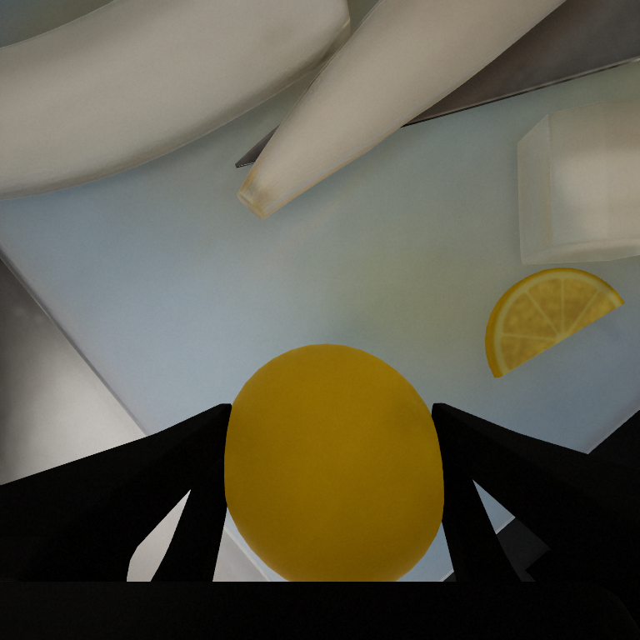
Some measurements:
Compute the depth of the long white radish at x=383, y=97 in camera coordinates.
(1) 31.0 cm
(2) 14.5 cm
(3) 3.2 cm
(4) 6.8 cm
2

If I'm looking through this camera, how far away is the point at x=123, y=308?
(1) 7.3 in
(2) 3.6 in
1

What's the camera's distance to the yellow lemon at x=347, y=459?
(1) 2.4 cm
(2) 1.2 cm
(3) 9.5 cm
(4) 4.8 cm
3

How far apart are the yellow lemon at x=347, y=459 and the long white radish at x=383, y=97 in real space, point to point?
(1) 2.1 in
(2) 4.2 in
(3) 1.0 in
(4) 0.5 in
2

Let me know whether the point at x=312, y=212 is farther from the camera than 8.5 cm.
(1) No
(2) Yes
2

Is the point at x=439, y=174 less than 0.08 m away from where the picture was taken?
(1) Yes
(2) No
2

